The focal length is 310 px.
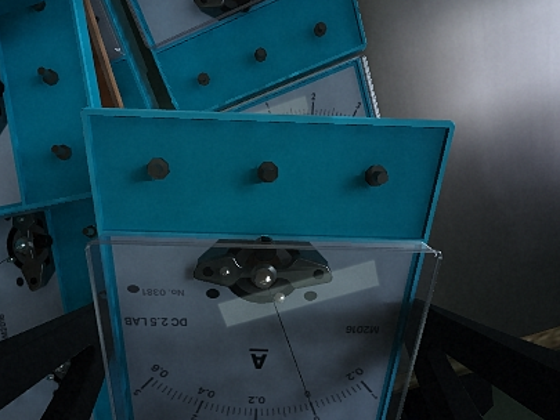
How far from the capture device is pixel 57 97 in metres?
0.12

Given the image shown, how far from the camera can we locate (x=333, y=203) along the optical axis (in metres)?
0.09

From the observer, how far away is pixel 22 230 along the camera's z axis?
0.13 metres

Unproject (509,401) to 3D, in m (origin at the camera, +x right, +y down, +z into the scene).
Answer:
(0.863, 0.737, 1.211)

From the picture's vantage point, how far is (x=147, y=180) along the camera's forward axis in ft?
0.27

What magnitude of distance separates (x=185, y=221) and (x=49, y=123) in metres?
0.08

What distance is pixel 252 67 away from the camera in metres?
0.15

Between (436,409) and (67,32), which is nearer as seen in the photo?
(436,409)

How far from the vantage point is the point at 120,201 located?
83 mm

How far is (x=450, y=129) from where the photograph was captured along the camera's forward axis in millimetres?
86

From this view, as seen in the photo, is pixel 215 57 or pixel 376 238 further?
pixel 215 57

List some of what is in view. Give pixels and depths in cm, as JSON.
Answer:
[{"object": "ammeter", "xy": [125, 40], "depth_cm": 14.9}]

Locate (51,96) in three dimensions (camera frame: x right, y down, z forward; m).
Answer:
(-0.087, -0.043, 0.116)

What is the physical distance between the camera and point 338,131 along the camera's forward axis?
0.278 ft

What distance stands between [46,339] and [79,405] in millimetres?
25

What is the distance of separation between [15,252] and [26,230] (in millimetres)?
13

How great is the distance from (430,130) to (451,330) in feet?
0.17

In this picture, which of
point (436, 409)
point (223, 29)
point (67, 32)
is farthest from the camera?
point (223, 29)
